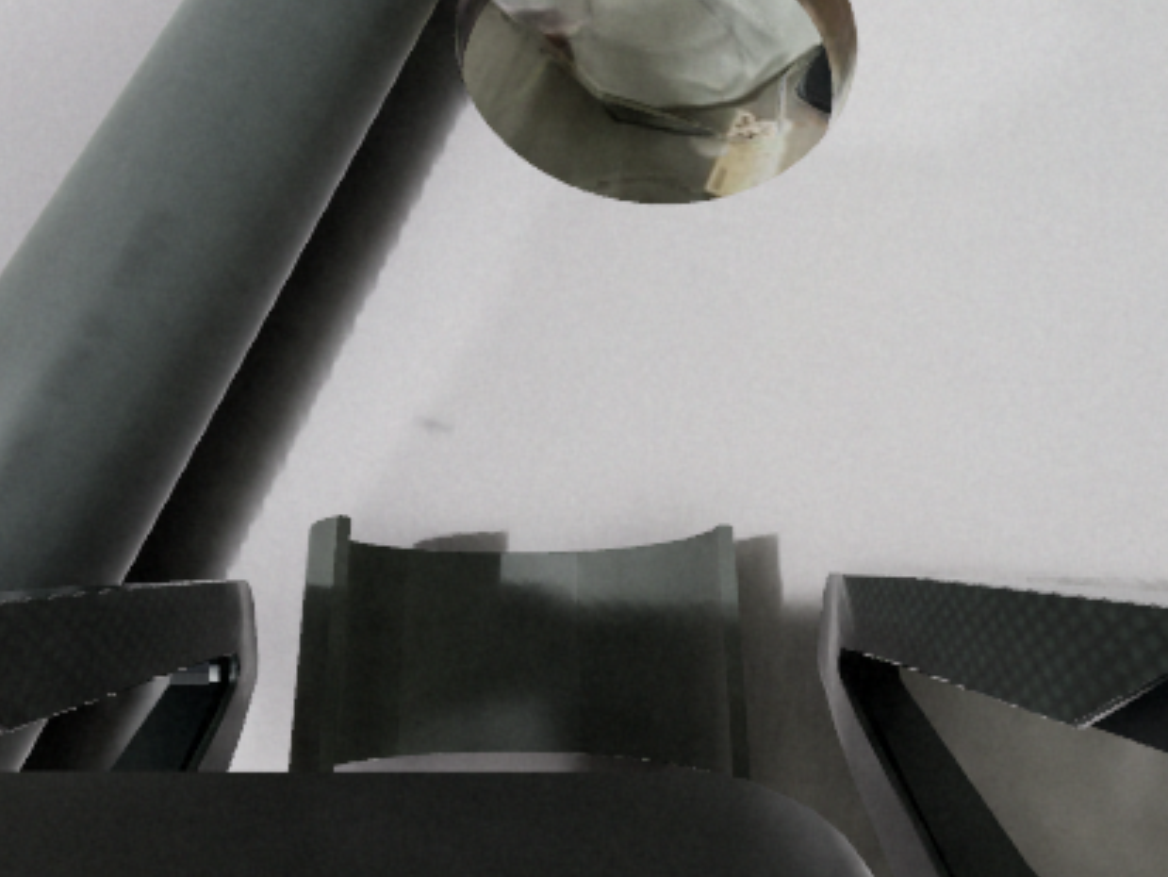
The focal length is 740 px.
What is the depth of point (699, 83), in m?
0.422
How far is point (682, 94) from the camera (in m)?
0.419
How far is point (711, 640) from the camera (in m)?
0.094
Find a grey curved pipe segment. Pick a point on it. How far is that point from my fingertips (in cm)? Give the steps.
Where the fingertips would meet: at (544, 636), depth ≈ 9.9 cm
Grey curved pipe segment: at (411, 654), depth ≈ 11.0 cm
Ahead = object depth - fingertip depth = 11.0 - 9.9 = 1.1 cm
Right of the fingertips ≈ -2.0 cm
Down from the fingertips ≈ 0.6 cm
Total distance = √(ahead² + right² + down²) = √(1.1² + (-2.0)² + 0.6²) = 2.4 cm
